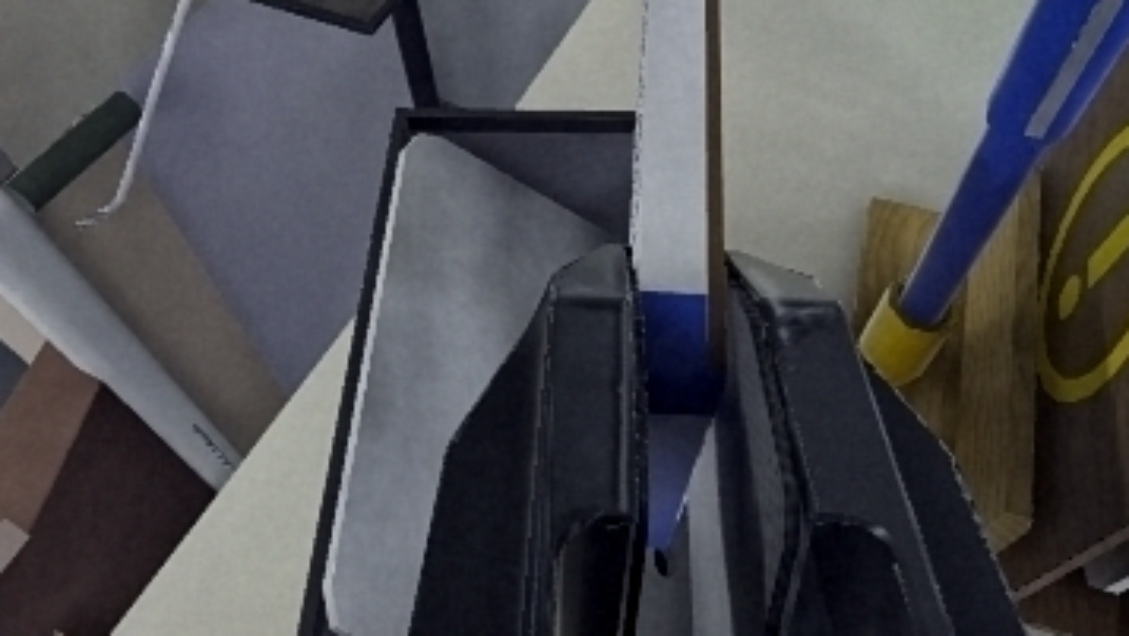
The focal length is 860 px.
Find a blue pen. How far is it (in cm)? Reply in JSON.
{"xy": [1079, 17], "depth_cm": 12.3}
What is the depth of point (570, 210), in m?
0.233
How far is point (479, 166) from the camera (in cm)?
21.2
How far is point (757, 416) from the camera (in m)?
0.071
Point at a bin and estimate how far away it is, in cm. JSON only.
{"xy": [602, 188], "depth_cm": 22.5}
